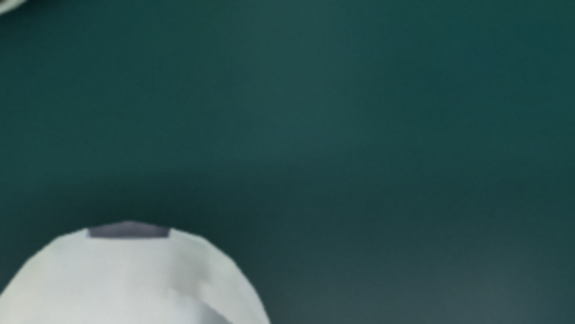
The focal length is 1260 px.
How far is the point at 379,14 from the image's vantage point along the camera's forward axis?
181 millimetres

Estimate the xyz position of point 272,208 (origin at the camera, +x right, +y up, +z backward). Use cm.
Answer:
(-0.2, -0.7, -17.8)

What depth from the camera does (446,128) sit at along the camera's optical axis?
181mm

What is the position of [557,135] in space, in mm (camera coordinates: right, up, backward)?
(38, 4, -183)

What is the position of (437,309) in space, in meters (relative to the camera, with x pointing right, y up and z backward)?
(0.021, -0.021, -0.180)

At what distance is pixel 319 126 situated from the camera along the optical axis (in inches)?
7.06

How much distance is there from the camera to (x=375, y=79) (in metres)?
0.18

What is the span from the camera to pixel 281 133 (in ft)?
0.59

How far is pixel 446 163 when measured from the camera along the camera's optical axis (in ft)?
0.59

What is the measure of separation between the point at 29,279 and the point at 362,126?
7.0 cm

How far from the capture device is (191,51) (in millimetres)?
178

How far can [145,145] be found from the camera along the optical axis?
176 millimetres

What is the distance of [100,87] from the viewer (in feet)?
0.58
